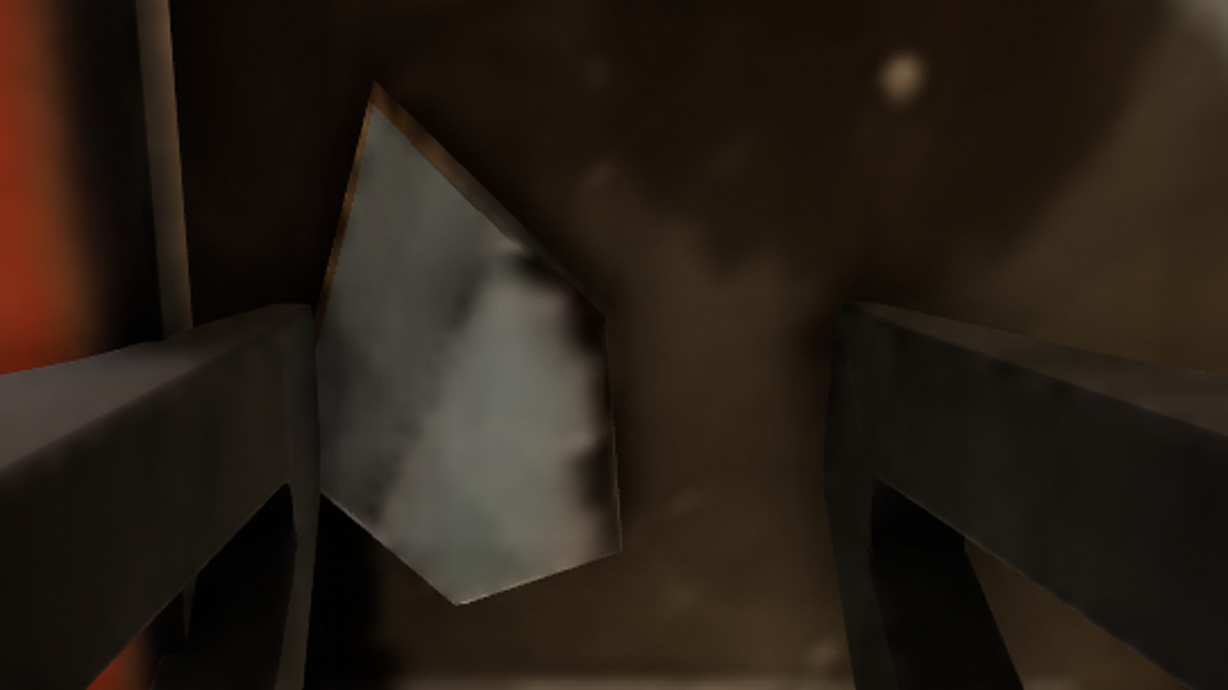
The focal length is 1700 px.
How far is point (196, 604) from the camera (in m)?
0.10
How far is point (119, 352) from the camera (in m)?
0.09
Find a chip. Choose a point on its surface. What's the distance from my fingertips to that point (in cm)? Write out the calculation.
Where the fingertips would meet: pixel (572, 389), depth ~ 11.9 cm
Chip: pixel (489, 482), depth ~ 12.2 cm
Forward = object depth - fingertip depth = 12.2 - 11.9 = 0.3 cm
Right of the fingertips ~ -0.6 cm
Down from the fingertips ~ 0.7 cm
Straight-line distance = sqrt(forward**2 + right**2 + down**2) = sqrt(0.3**2 + (-0.6)**2 + 0.7**2) = 1.0 cm
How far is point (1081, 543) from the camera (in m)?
0.07
